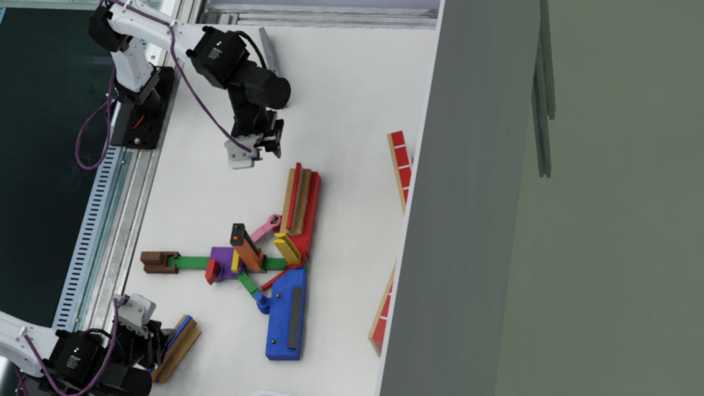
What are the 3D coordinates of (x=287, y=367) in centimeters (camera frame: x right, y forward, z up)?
(-11.9, 207.9, -31.5)

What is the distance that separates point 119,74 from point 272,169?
357 mm

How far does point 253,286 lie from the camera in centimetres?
213.4

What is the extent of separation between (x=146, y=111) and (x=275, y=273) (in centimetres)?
47.0

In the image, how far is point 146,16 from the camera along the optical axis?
1.923m

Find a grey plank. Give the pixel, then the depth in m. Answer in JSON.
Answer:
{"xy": [271, 62], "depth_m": 2.338}

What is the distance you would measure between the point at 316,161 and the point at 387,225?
212 millimetres

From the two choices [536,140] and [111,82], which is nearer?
[111,82]

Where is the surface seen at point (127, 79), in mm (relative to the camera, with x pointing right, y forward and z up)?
(-444, 2213, 234)

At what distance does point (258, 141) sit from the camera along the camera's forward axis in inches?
76.62

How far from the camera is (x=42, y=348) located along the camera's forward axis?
1.818m

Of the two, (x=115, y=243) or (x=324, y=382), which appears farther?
(x=115, y=243)

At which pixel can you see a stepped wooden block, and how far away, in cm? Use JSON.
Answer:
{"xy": [302, 179], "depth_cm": 219.8}

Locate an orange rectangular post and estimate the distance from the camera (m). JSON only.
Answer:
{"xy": [247, 258], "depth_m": 2.112}

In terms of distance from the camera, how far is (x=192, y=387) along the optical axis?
6.887 feet

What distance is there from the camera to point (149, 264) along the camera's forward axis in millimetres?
2207

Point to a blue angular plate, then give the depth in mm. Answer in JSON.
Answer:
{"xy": [280, 331], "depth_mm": 2078}

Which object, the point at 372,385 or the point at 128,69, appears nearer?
the point at 372,385

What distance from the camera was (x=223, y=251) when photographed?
219.0 cm

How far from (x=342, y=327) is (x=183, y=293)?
0.331 m

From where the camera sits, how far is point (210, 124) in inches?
92.66
